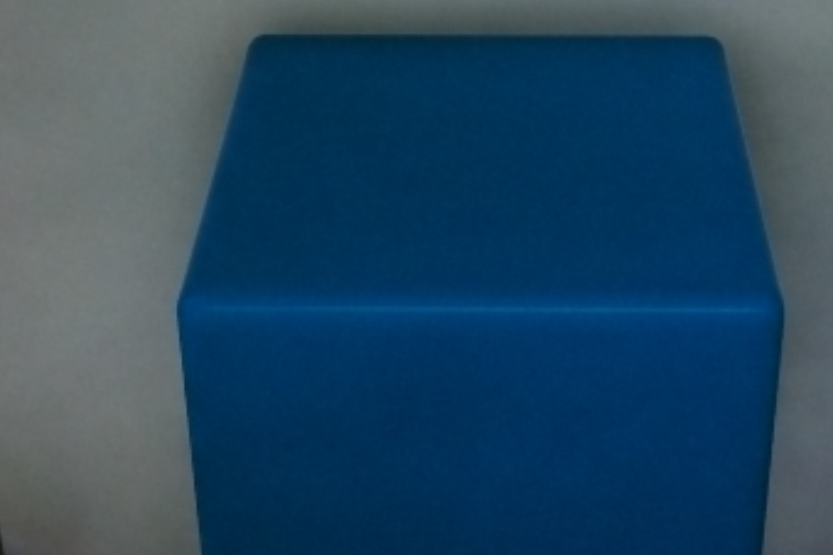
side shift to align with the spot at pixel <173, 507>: left by 0.04m
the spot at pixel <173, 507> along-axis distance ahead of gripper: 0.04m
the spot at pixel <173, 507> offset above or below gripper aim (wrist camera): down by 0.04m
